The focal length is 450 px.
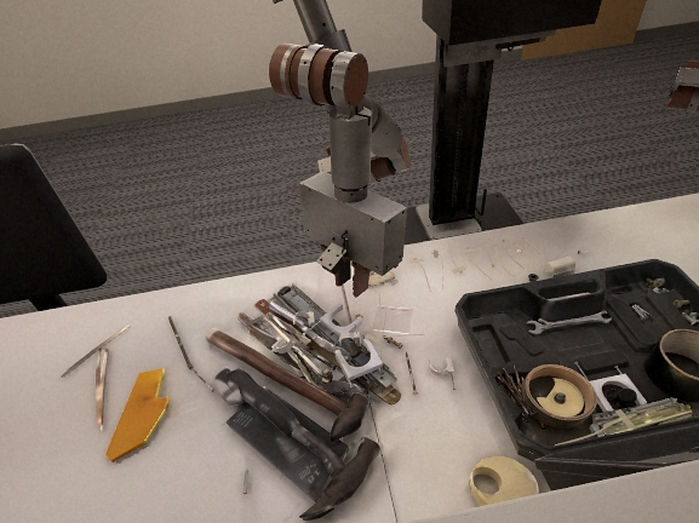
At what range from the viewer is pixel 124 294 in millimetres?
1964

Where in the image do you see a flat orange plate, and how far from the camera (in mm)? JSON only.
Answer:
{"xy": [139, 411], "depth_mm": 667}

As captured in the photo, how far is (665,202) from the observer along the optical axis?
0.93 metres

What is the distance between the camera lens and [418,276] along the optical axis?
2.732 ft

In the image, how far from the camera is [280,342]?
0.72 meters

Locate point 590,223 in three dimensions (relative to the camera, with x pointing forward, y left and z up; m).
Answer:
(0.901, -0.478, 0.076)

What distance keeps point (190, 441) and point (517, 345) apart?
0.50 metres

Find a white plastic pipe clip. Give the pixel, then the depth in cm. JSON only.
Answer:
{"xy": [624, 380], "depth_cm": 62.9}

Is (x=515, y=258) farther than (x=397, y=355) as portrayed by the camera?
Yes

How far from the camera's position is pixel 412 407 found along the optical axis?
2.107 ft

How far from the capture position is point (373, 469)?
1.920 ft

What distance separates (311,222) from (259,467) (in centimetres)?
33.6

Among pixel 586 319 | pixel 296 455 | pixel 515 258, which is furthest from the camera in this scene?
pixel 515 258

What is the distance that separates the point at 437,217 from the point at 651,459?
1002 millimetres

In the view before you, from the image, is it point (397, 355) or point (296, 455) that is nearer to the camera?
point (296, 455)

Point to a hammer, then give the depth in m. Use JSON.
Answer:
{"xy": [244, 384], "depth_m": 0.649}

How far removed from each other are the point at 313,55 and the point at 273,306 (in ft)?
1.43

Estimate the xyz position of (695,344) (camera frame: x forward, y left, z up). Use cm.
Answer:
(63.6, -48.5, -11.6)

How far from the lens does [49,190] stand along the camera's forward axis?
978 mm

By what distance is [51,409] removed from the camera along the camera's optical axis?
2.267 feet
